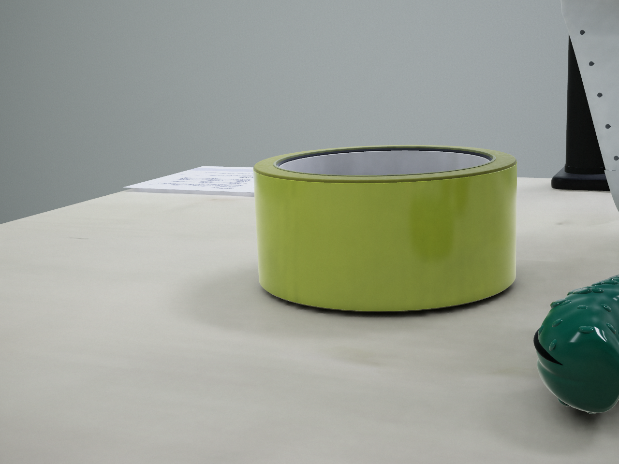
**What's the depth of the point at (308, 360) in this frame? Answer in centimeters. Round it. Return JSON.**
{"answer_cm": 25}

**What's the depth of the paper sheet at (231, 175) in this frame? Answer in centimeters. Round it. Return JSON.**
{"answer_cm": 61}

**What's the depth of the point at (422, 401) in this frame? Answer in centimeters. Round it. Return JSON.**
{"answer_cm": 22}

**What's the depth of the yellow green tape roll at (441, 254) in this frame? Answer in centimeters. Round it. Return JSON.**
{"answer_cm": 28}

**What's the depth of the point at (349, 214) in this frame? Answer in centimeters. Round it. Return JSON.**
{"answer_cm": 28}

**What's the depth of the point at (463, 202) in this frame? Answer in centimeters. Round it. Return JSON.**
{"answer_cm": 28}

**depth from camera for the point at (467, 367)
Answer in centimeters. Round it. Return JSON.**
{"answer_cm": 24}

**Is it the point at (617, 72) or the point at (158, 408) that's farther from the camera? Return JSON.**
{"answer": "point at (617, 72)"}

